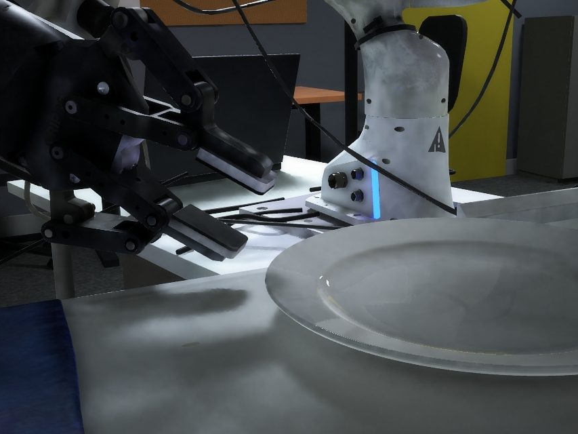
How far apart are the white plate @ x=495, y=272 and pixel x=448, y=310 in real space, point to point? 58 mm
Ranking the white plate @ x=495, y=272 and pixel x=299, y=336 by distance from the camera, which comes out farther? The white plate @ x=495, y=272
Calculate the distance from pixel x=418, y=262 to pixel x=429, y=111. 563 mm
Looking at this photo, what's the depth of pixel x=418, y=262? 366 mm
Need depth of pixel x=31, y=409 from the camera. 230 mm
